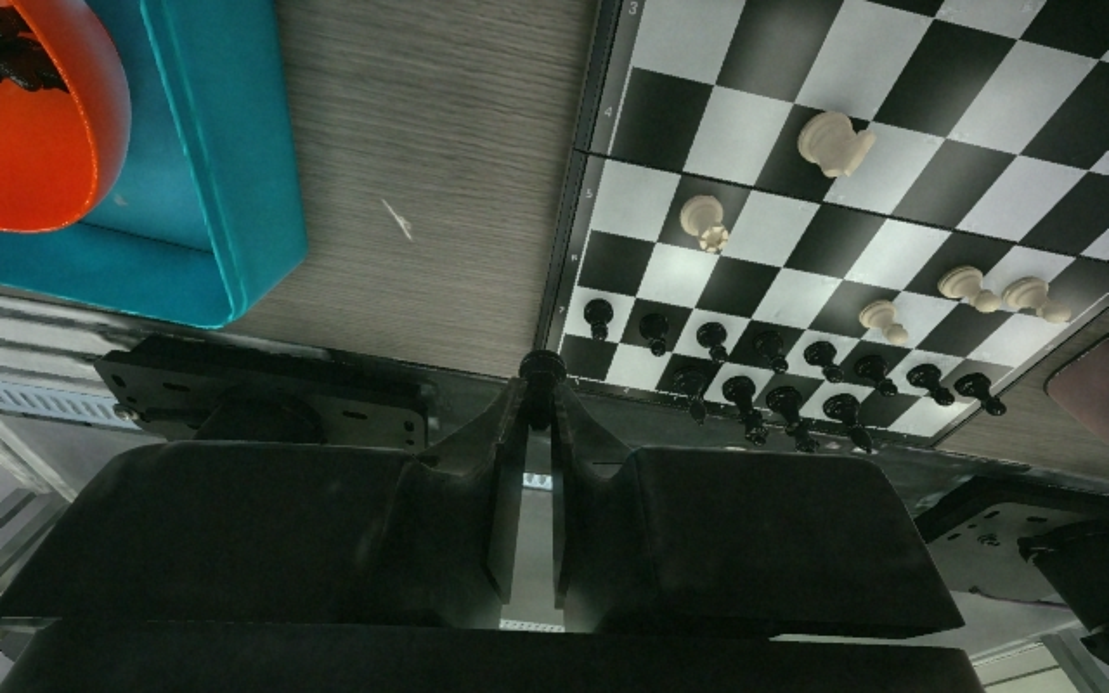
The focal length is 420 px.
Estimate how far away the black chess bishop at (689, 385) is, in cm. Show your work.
Actual span ≈ 3.0 cm
Endpoints: (689, 365), (689, 415)
Span in pixels = 415 - 365 = 50 px
Distance = focal length * actual span / span in pixels = 420 * 3.0 / 50 = 25.2 cm
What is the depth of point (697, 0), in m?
0.141
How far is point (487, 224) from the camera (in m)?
0.214
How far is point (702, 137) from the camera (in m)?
0.167
